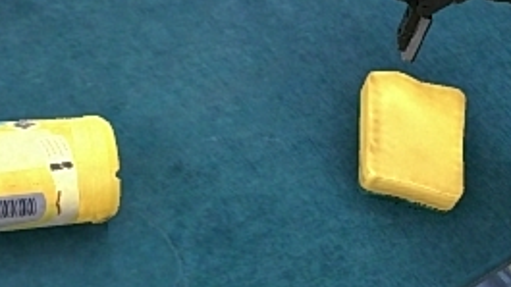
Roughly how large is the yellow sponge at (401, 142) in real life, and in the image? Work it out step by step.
Actual span ≈ 7.4 cm
Edges: (356, 141), (462, 144)
Apparent span = sqrt((462 - 356)^2 + (144 - 141)^2) = 106 px
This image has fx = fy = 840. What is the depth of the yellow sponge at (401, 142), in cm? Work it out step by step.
Distance = focal length * actual span / apparent span = 840 * 7.4 / 106 = 58.6 cm
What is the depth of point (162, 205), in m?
0.507
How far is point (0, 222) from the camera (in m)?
0.434
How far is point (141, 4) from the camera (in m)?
0.600
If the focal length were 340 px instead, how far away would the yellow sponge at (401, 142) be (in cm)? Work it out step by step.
Distance = focal length * actual span / apparent span = 340 * 7.4 / 106 = 23.7 cm
